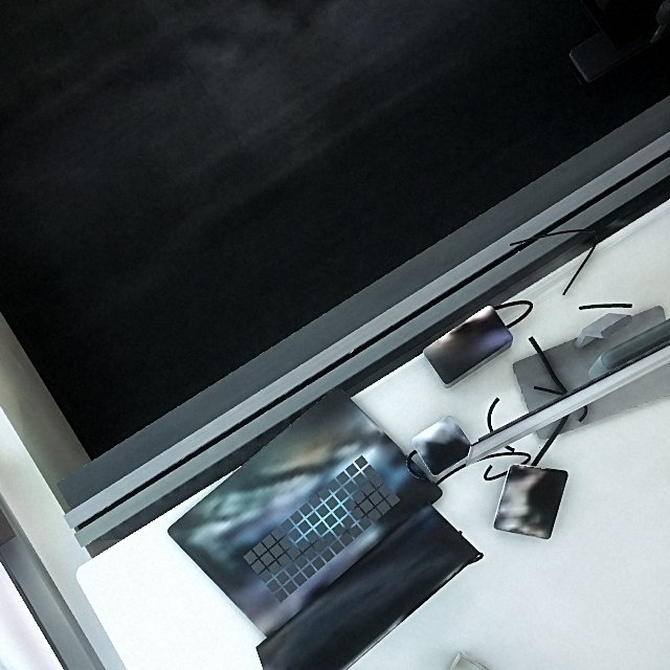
* **closest to lens, the flat rectangular panel @ <640, 360> or the dark glossy box @ <486, 340>:** flat rectangular panel
* **closer: pixel <538, 419> or the charger @ <540, 487>:** pixel <538, 419>
* **measured distance the open laptop @ <322, 485> to the dark glossy box @ <486, 340> (m):** 0.34
